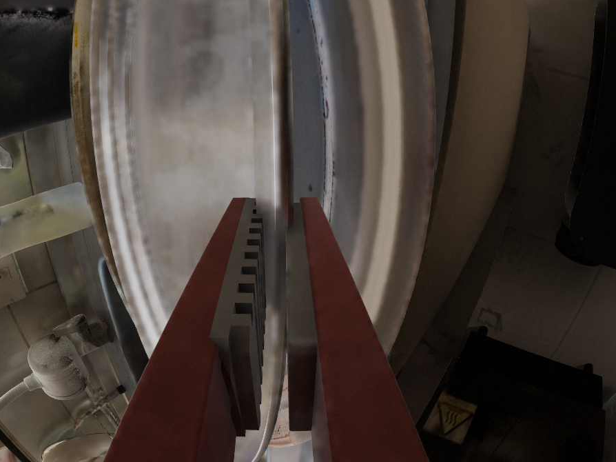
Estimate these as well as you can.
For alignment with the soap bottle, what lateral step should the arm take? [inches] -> left by 12.0
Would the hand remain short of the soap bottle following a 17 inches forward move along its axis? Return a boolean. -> false
